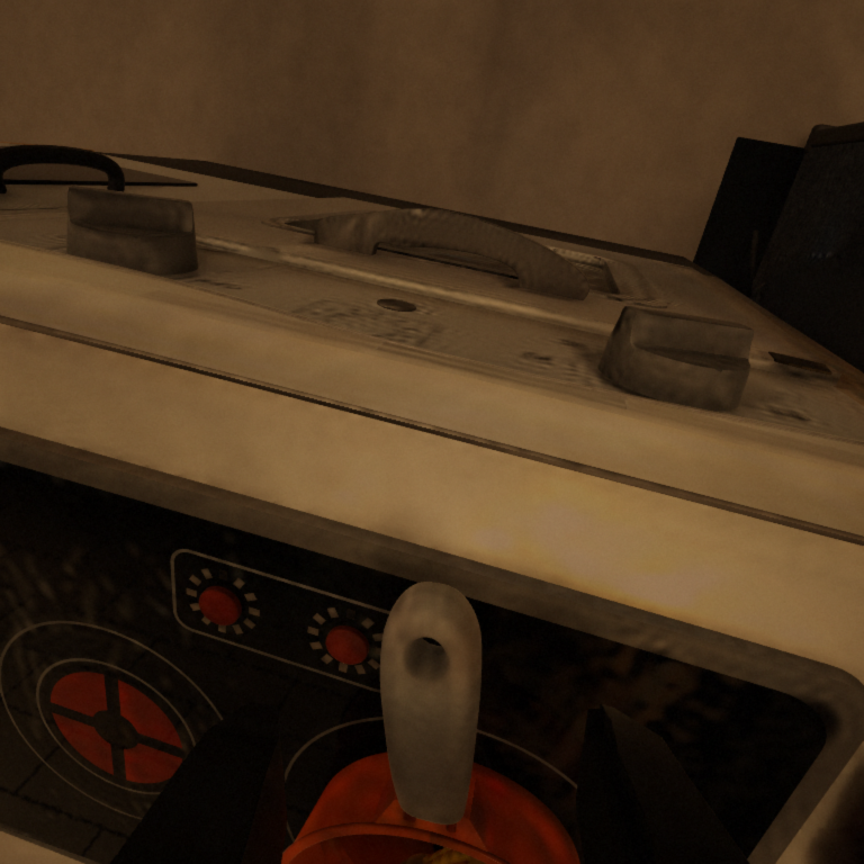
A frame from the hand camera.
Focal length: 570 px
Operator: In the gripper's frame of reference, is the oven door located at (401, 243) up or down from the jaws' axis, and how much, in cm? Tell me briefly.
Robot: Move 8.5cm up.
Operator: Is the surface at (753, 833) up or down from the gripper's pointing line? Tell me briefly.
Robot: It's down in the gripper's frame.
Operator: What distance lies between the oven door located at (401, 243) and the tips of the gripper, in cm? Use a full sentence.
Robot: Measured from the fingertips, the oven door located at (401, 243) is 21.6cm away.
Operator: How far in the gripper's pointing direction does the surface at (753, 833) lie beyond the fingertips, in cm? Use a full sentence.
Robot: The fingertips would draw level with the surface at (753, 833) after a forward move of 2.9cm.
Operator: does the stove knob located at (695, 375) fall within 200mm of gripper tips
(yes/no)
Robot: yes
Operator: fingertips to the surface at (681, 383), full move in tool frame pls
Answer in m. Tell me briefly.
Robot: Move the gripper 0.068m to the right, 0.050m up and 0.074m forward.
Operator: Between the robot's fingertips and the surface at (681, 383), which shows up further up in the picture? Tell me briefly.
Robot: The surface at (681, 383) is further up in the picture.
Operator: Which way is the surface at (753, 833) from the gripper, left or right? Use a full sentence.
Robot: With respect to the fingers, the surface at (753, 833) is located on the right.
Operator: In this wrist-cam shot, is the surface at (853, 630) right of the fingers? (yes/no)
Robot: yes
